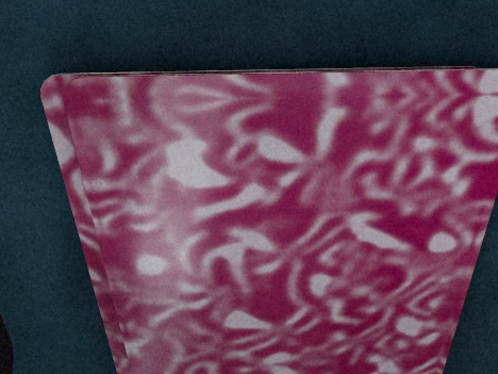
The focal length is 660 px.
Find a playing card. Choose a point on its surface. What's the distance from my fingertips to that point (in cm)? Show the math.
Where the fingertips would meet: at (305, 281), depth ~ 9.5 cm
Playing card: at (297, 302), depth ~ 10.7 cm
Ahead = object depth - fingertip depth = 10.7 - 9.5 = 1.2 cm
Right of the fingertips ~ 0.0 cm
Down from the fingertips ~ 0.4 cm
Distance = sqrt(ahead**2 + right**2 + down**2) = sqrt(1.2**2 + 0.0**2 + 0.4**2) = 1.3 cm
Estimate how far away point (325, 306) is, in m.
0.11
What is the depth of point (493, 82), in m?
0.08
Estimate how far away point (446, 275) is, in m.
0.10
